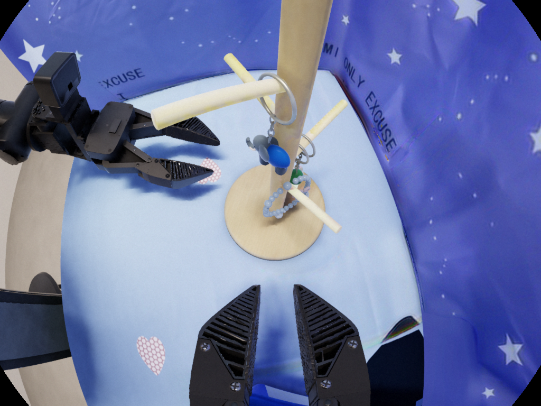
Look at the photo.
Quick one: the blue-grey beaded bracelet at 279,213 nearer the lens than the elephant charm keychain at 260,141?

no

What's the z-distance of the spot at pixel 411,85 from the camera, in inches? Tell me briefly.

The spot at pixel 411,85 sits 8.7 in from the camera.

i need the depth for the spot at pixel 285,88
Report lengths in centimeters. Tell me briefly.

Along the camera's viewing axis, the spot at pixel 285,88 is 8.6 cm out.

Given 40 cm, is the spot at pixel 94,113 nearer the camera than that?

yes

